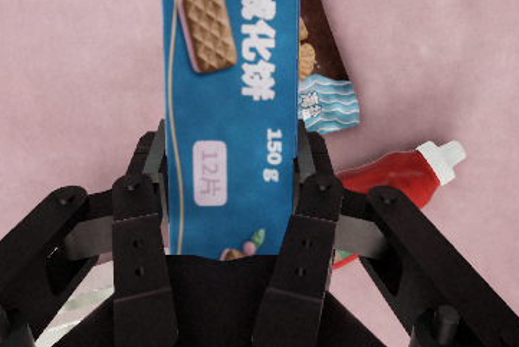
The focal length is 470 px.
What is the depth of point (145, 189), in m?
0.140
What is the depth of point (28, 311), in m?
0.118
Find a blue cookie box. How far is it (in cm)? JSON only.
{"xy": [222, 23], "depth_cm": 14.8}
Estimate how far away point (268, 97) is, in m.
0.152
